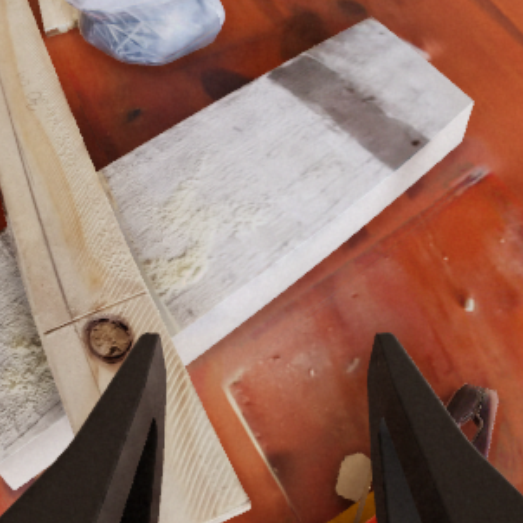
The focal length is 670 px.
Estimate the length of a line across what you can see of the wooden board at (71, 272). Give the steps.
True size ≈ 4.6 cm
Opposite edges: (25, 293), (127, 248)
Size in pixels = √((127 − 25)² + (293 − 248)²) = 111 px
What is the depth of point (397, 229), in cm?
32.7
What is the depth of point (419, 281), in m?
0.307
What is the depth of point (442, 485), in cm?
7.6
